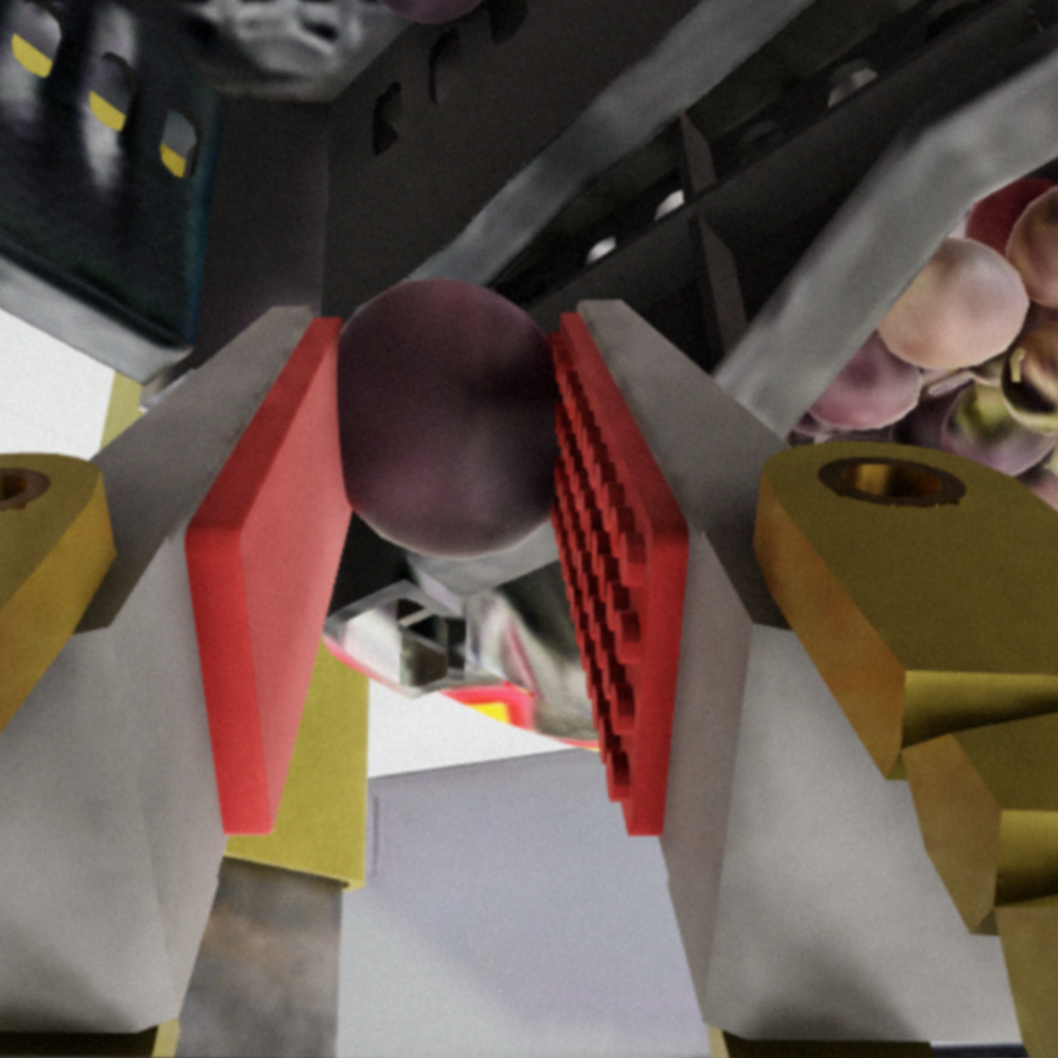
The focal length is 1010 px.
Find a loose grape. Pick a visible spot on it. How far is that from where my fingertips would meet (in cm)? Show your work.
Where the fingertips would meet: pixel (447, 419), depth ≈ 10.7 cm
Loose grape: pixel (461, 456), depth ≈ 9.6 cm
Forward = object depth − fingertip depth = 9.6 − 10.7 = -1.1 cm
Right of the fingertips ≈ 0.1 cm
Down from the fingertips ≈ 0.5 cm
Distance = √(forward² + right² + down²) = √((-1.1)² + 0.1² + 0.5²) = 1.2 cm
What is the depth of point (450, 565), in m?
0.17
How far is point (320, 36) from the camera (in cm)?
22.1
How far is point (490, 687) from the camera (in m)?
0.21
